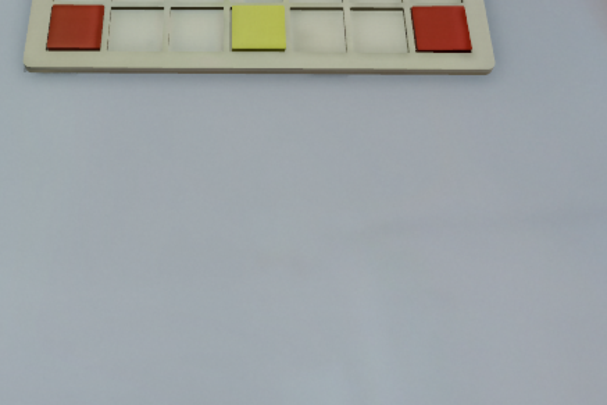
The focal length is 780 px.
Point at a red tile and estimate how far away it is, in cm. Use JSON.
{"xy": [427, 24], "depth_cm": 37.1}
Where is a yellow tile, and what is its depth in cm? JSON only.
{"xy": [268, 29], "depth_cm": 37.1}
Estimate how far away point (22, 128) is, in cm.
35.5
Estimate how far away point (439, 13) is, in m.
0.374
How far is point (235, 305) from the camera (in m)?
0.315
